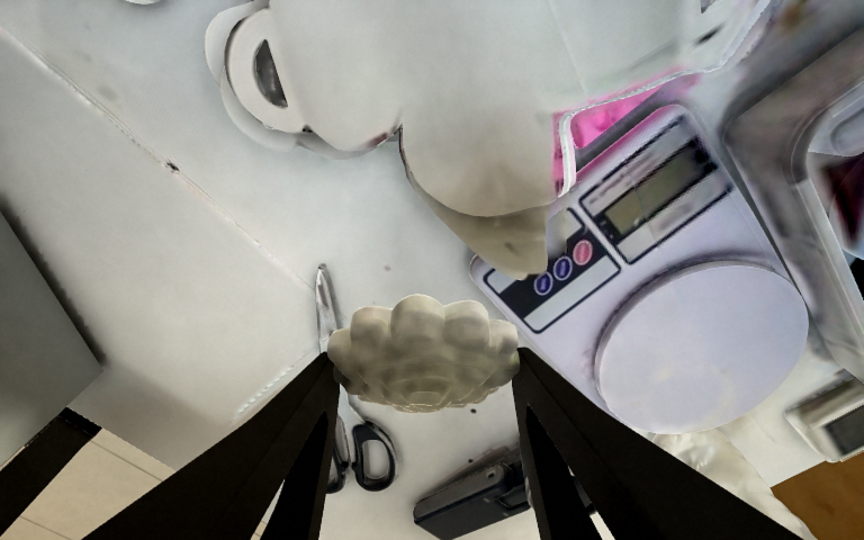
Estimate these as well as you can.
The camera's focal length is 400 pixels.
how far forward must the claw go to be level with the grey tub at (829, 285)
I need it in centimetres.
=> 11.0cm
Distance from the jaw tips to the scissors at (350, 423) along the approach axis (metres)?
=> 0.124m
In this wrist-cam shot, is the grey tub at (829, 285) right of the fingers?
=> yes
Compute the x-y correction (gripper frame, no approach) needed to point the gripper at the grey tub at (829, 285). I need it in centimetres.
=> right by 24.0cm / down by 5.2cm
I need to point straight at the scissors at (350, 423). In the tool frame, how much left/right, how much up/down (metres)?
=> left by 0.058m / down by 0.183m
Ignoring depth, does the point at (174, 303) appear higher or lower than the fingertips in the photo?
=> higher
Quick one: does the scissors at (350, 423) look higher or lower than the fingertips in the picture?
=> lower
